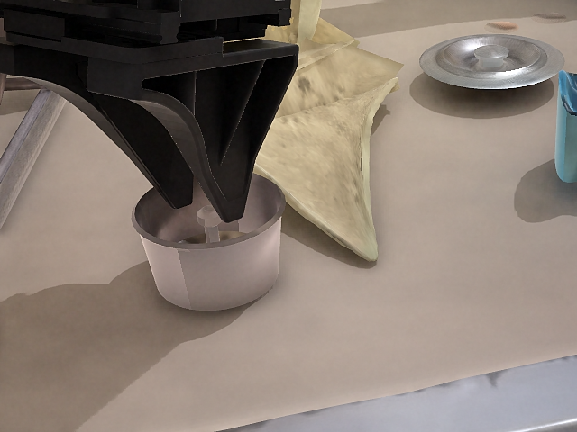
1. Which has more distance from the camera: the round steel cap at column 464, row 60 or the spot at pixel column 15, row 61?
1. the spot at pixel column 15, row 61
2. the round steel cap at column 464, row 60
2
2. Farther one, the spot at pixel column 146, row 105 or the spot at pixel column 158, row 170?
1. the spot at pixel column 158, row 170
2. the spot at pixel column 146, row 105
1
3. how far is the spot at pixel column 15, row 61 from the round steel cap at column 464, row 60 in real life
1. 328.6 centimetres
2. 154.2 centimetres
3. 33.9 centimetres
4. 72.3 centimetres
3
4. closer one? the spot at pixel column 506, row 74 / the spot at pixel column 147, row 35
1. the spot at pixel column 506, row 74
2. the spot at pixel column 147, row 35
2
